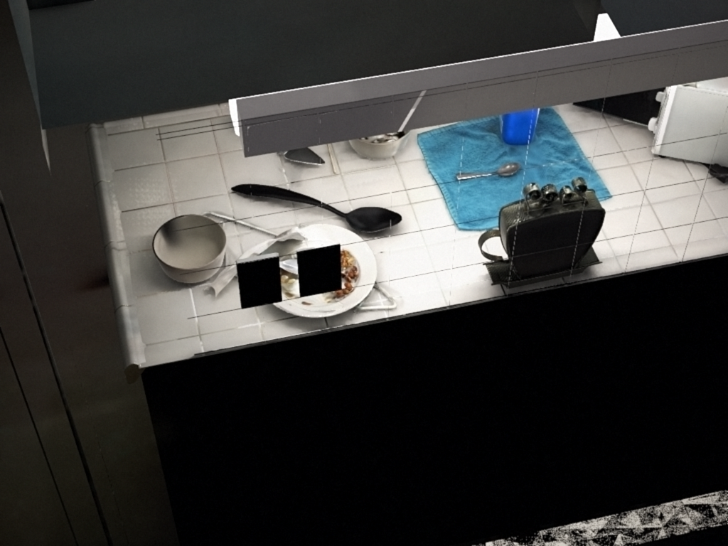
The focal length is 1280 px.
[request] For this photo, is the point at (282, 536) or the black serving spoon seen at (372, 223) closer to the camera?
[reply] The black serving spoon seen at (372, 223) is nearer.
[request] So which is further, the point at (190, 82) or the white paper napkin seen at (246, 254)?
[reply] I'd go with the white paper napkin seen at (246, 254).
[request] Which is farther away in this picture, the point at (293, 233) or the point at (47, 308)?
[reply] My answer is the point at (47, 308).
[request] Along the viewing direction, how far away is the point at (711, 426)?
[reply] 2.88 meters or so.
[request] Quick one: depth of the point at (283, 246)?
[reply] About 2.35 meters from the camera.
